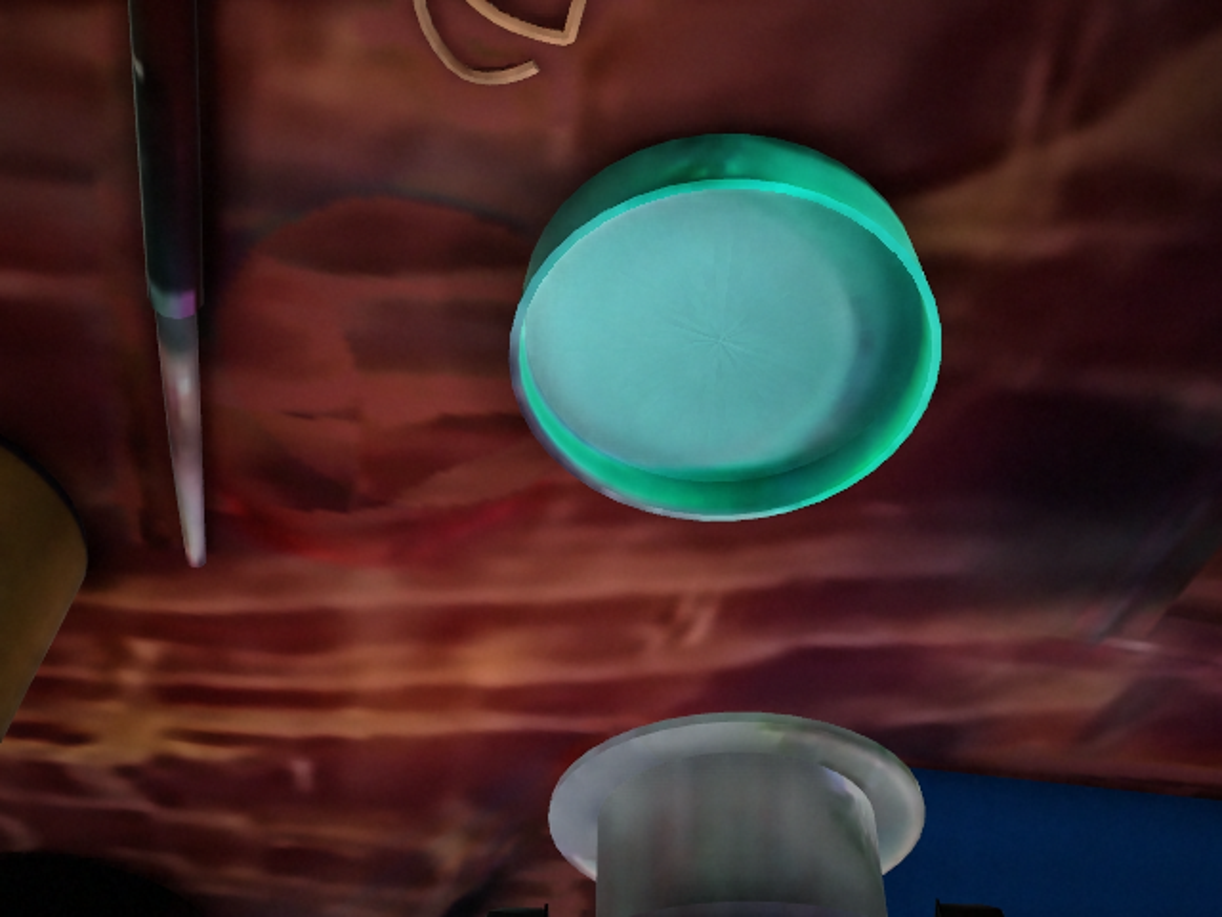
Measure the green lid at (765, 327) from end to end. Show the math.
Real size ≈ 6.6 cm
Opposite edges: (511, 327), (941, 327)
Size in the image = 941 − 511 = 430 px
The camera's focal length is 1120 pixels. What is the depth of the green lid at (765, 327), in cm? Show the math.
Depth = focal length × real size / size in the image = 1120 × 6.6 / 430 = 17.2 cm
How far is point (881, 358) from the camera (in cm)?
18.1
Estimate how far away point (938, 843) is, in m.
0.26
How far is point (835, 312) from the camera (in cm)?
17.5
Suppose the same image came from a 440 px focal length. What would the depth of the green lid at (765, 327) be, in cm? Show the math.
Depth = focal length × real size / size in the image = 440 × 6.6 / 430 = 6.8 cm
